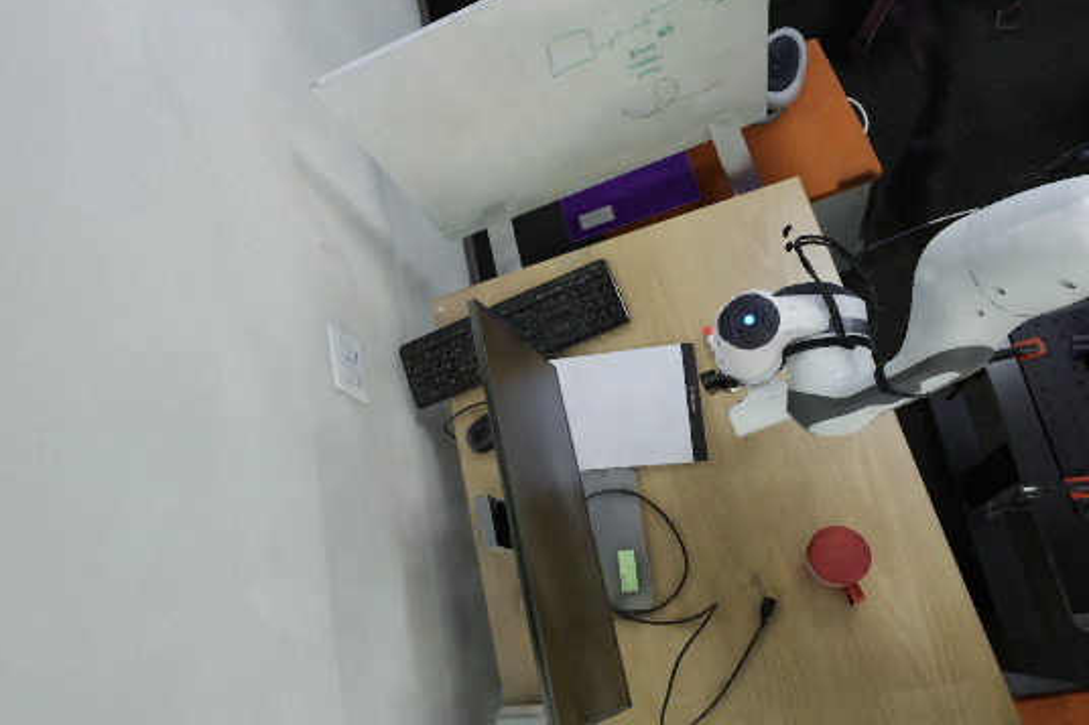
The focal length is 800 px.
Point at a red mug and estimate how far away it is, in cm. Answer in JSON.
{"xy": [846, 547], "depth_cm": 117.2}
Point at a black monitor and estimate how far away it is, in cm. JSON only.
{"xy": [551, 502], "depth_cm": 108.2}
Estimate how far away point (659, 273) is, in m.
1.500
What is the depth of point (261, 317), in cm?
114.2
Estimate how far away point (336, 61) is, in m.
1.778
